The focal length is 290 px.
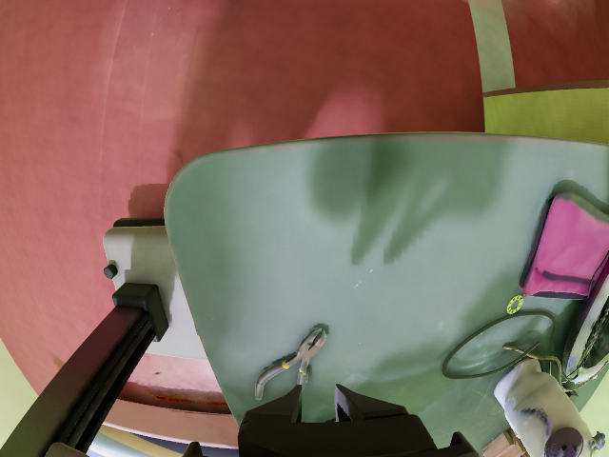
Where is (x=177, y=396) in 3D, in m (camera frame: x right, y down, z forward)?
(-0.652, 0.862, 1.193)

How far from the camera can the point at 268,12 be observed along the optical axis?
0.69 meters

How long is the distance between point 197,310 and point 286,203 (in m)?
0.12

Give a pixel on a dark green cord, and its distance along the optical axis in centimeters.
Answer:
(444, 371), 24.8 centimeters

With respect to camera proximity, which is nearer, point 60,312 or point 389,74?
point 389,74

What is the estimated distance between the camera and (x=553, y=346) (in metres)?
0.25

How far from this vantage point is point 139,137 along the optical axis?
80.2 cm

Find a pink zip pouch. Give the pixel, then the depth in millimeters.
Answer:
[564,258], 193 millimeters

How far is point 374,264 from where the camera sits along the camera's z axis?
8.32 inches

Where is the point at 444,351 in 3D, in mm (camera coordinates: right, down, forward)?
(140, 123, 244)

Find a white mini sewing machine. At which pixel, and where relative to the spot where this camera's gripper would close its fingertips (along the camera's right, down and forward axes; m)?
(555, 413), offset (0.250, 0.085, 0.004)

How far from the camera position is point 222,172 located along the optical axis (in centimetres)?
18.9

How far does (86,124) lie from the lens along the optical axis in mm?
776

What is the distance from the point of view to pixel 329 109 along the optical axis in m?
0.79

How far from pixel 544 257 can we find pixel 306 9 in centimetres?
86.6

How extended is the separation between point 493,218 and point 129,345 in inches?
30.26

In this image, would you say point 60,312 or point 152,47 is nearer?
point 152,47

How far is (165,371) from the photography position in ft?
3.71

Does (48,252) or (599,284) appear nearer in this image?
(599,284)

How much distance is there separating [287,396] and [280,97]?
0.80m

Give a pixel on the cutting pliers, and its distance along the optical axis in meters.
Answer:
(304, 356), 0.233 meters
